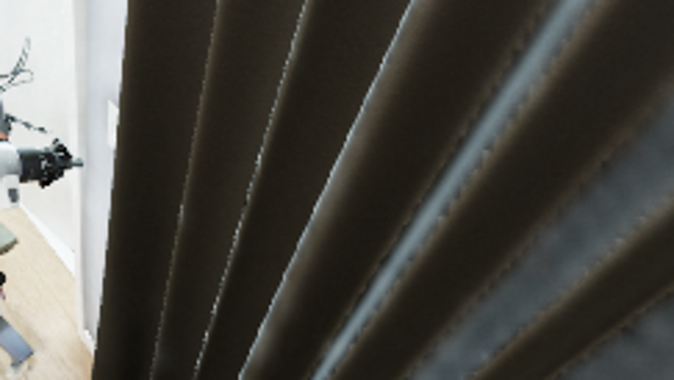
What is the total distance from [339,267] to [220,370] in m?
0.551

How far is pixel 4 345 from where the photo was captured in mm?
1831

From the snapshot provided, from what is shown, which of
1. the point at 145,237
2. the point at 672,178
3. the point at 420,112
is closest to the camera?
the point at 672,178

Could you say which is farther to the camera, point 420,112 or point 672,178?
point 420,112

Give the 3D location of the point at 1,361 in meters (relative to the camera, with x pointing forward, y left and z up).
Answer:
(1.913, 1.202, -0.616)

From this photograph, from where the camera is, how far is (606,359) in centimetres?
68.0

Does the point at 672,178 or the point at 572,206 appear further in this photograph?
the point at 572,206

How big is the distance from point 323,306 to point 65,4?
0.815m

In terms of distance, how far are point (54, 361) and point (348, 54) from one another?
1820mm

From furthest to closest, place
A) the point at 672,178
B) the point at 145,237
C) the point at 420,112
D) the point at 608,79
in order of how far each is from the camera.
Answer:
the point at 145,237 → the point at 420,112 → the point at 608,79 → the point at 672,178

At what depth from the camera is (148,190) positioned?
1.058 meters

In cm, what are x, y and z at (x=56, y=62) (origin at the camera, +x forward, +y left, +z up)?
(169.9, 84.8, 38.7)

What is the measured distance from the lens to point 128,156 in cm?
97.0

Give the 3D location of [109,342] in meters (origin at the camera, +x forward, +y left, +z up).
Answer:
(1.395, 0.573, -0.384)

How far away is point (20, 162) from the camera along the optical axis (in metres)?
1.092

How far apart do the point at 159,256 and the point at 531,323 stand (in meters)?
0.844

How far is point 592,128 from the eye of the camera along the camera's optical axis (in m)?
0.583

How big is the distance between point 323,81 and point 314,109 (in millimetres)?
42

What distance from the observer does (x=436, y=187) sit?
0.741 m

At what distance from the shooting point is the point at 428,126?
673mm

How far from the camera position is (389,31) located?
0.699 metres

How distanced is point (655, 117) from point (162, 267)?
3.216 feet
